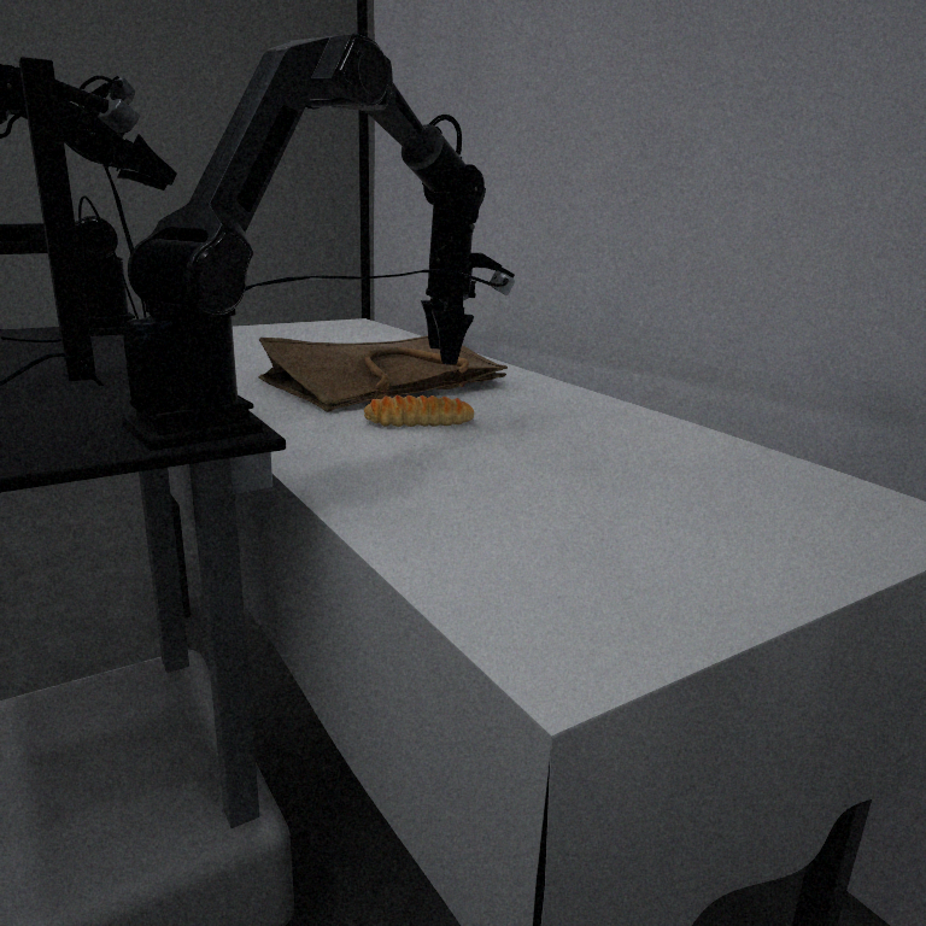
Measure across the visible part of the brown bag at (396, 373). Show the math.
Physical span ~ 42.3 cm
Edges: (259, 375), (495, 372)
Span in the image = sqrt((495 - 259)**2 + (375 - 372)**2) = 236 px
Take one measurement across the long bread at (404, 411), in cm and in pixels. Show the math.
Physical span ~ 16.2 cm
Edges: (364, 411), (473, 411)
Span in the image = 473 - 364 = 109 px
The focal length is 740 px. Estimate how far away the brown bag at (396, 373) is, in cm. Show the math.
Distance = focal length * physical span / span in the image = 740 * 42.3 / 236 = 132.6 cm
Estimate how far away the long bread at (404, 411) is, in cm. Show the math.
Distance = focal length * physical span / span in the image = 740 * 16.2 / 109 = 110.0 cm
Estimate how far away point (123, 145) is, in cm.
106.9
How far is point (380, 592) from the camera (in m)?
0.661
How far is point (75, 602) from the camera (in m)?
1.994
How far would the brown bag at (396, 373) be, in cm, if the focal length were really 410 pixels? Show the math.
Distance = focal length * physical span / span in the image = 410 * 42.3 / 236 = 73.5 cm
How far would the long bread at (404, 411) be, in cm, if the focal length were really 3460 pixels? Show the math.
Distance = focal length * physical span / span in the image = 3460 * 16.2 / 109 = 514.2 cm
